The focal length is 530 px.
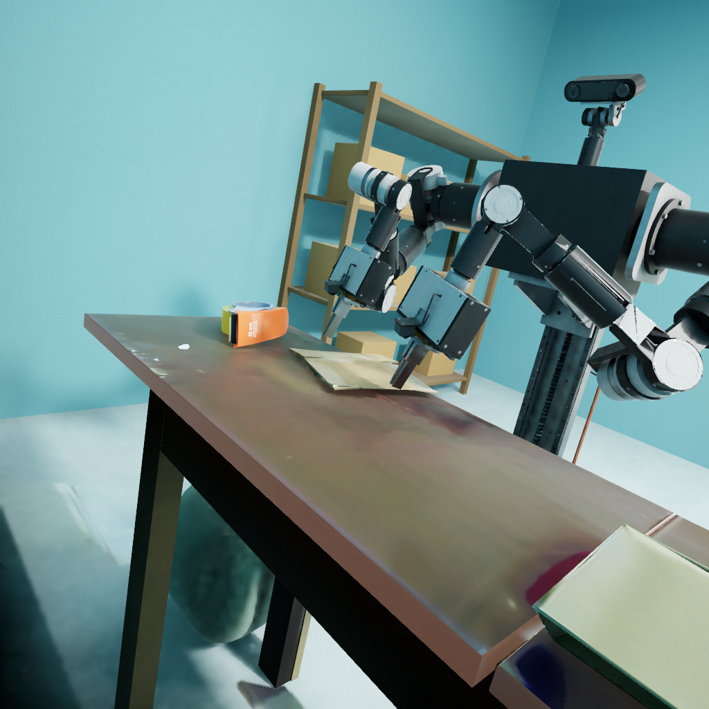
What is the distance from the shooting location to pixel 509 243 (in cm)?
125.3

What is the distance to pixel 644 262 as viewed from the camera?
3.486ft

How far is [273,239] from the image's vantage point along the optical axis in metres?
2.667

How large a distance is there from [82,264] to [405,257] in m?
1.398

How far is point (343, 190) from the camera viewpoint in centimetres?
257.9

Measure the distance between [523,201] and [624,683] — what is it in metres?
0.563

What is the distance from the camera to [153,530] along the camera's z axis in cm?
83.3

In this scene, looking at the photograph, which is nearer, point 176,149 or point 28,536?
point 28,536

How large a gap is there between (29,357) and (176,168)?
0.961m

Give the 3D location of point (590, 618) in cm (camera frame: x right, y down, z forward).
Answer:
(15.3, 17.1, 34.1)

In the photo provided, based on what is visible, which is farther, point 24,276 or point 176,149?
point 176,149

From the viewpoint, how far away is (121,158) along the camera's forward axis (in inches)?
80.93

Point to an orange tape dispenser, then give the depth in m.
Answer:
(266,326), 0.977 m

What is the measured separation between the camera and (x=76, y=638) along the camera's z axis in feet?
3.897

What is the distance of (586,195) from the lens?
111.7 cm

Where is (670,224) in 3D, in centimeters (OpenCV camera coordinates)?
(61.3, -25.2, 102.4)

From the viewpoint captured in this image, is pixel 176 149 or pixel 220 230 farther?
pixel 220 230

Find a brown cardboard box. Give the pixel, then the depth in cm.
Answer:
(343, 369), 89.1 cm

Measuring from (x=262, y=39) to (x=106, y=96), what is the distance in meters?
0.745
